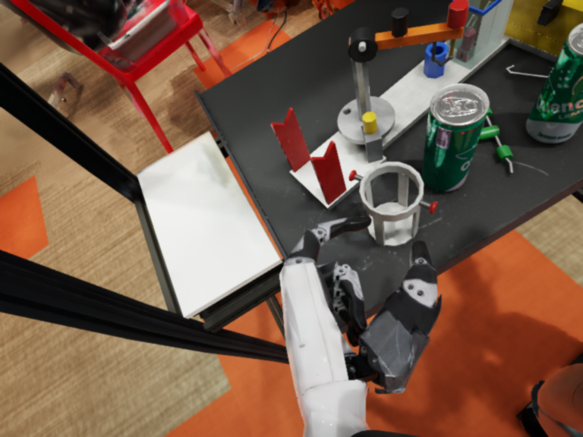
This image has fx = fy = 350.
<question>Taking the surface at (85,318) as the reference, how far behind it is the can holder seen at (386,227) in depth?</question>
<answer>10.1 centimetres</answer>
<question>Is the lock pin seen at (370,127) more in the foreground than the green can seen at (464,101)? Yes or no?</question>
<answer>no</answer>
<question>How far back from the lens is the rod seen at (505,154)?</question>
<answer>42.1 centimetres</answer>
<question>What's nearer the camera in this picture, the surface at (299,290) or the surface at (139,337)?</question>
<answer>the surface at (299,290)</answer>
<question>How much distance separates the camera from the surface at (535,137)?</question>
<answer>42.4 centimetres</answer>
